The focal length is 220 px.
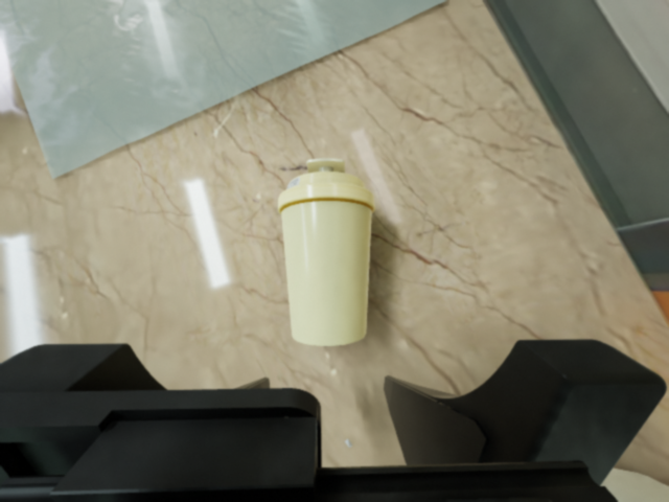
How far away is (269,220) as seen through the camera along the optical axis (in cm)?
25.6

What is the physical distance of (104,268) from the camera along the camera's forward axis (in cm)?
24.3

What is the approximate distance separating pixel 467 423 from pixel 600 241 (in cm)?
33.9

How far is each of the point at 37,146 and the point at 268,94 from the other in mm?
287

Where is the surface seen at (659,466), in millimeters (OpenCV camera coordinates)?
(318, 212, 216)

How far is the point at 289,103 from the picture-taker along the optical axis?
28.4 cm

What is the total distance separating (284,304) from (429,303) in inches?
6.20

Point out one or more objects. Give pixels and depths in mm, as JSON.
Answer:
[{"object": "beige cup", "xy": [338, 261], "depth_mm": 170}]

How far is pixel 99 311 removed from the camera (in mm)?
235

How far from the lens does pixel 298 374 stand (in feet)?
0.744

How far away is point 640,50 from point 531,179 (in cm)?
12.0

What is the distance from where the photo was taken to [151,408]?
31mm

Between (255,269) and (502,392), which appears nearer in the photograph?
(502,392)

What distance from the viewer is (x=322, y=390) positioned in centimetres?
22.4

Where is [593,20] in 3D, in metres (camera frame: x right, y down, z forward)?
(0.255, -0.227, 0.217)

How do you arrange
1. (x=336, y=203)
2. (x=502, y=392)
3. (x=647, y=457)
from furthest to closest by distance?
1. (x=647, y=457)
2. (x=336, y=203)
3. (x=502, y=392)

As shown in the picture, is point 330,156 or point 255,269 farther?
point 330,156

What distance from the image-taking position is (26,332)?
23.1 centimetres
